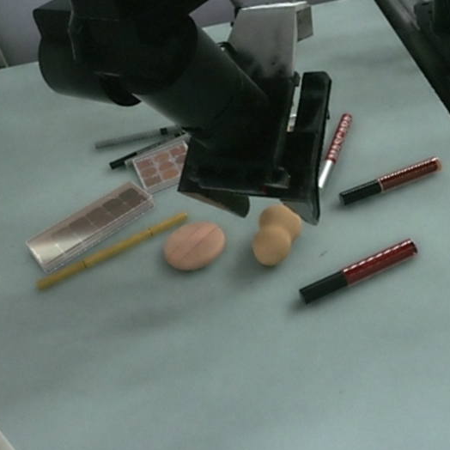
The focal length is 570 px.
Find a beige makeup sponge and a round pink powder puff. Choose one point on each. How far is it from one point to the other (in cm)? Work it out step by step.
Beige makeup sponge: at (272, 252), depth ≈ 48.1 cm
Round pink powder puff: at (199, 251), depth ≈ 51.8 cm
Gap across the image ≈ 6.5 cm
Depth gap = 51.8 − 48.1 = 3.7 cm
Distance = √(gap across the image² + depth gap²) = √(6.5² + 3.7²) = 7.5 cm
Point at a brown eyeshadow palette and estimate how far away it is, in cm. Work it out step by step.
Pixel: (100, 218)
Edges: (34, 258), (145, 191)
Apparent size = √((145 − 34)² + (258 − 191)²) = 130 px
Actual size ≈ 12.7 cm
Depth = focal length × actual size / apparent size = 570 × 12.7 / 130 = 55.7 cm
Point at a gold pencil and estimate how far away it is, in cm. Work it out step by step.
Pixel: (95, 257)
Edges: (84, 264), (186, 214)
Apparent size = √((186 − 84)² + (264 − 214)²) = 114 px
Actual size ≈ 10.7 cm
Depth = focal length × actual size / apparent size = 570 × 10.7 / 114 = 53.5 cm
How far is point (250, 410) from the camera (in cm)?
38.9
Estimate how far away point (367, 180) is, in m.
0.57
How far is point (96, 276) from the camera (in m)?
0.53
